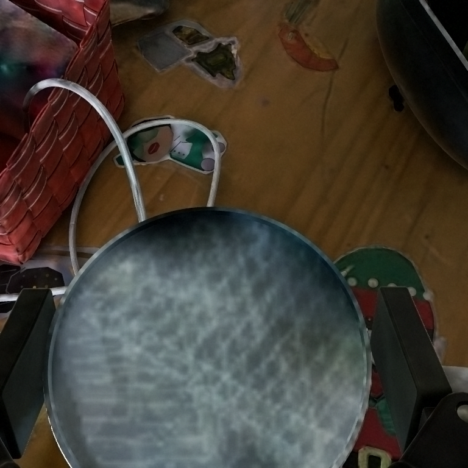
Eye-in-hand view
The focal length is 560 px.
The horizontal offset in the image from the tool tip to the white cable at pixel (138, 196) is 32 mm left.
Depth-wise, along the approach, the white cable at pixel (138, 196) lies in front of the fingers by 63 mm.
